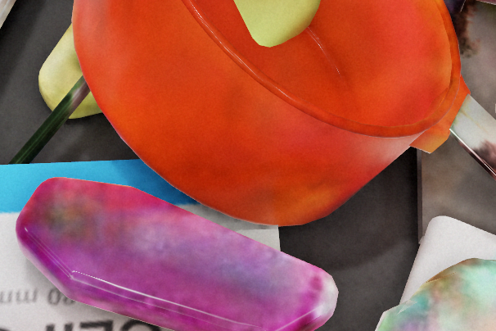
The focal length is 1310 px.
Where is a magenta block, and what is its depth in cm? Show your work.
Location: (218, 282)
Edges: (18, 217), (332, 314)
Size in the image = √((332 − 18)² + (314 − 217)²) = 329 px
Physical size ≈ 5.9 cm
Distance = focal length × physical size ÷ size in the image = 1310 × 5.9 ÷ 329 = 23.5 cm
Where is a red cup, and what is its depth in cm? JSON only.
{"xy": [298, 165], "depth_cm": 23.9}
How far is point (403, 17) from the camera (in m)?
0.281
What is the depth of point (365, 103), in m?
0.287
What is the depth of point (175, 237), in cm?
23.6
